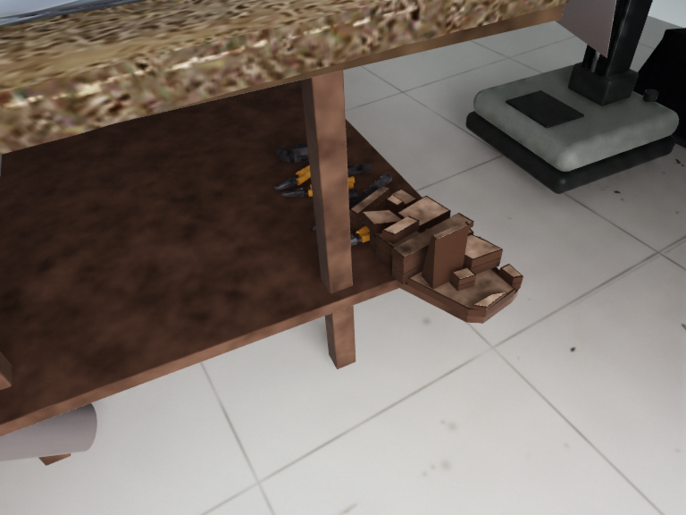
* **greater camera distance (the brown wood offcut at [439, 258], the yellow handled pliers at [299, 180]):** The yellow handled pliers.
* **measured distance the brown wood offcut at [439, 258] to the yellow handled pliers at [299, 180]:** 0.48 meters.
* **measured distance the spot at [537, 105] to the spot at [631, 54]:** 0.31 meters.
* **measured depth of the spot at [619, 67]:** 1.62 meters.
